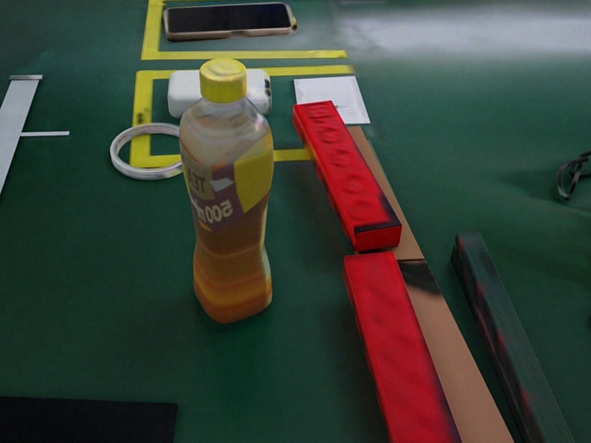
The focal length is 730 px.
Q1. how far is the black bar located at x=481, y=274 from the tea bottle located at x=223, y=142 in real life
A1. I get 0.256 m.

Q2. How far does the camera sit from the beige cased phone located at x=261, y=24?
A2. It's roughly 0.993 m from the lens.

Q3. Say the depth of the black bar located at x=481, y=274.
A3. About 0.611 m from the camera.

Q4. The tea bottle located at x=223, y=142 closer than the black glasses located at x=582, y=159?
A4. yes

Q5. Compute the depth of the point at x=435, y=320 in camera coordinates.
A5. 0.590 m from the camera.

Q6. Need depth of the long red block located at x=418, y=376 from the camera.
A6. Looks like 0.519 m.

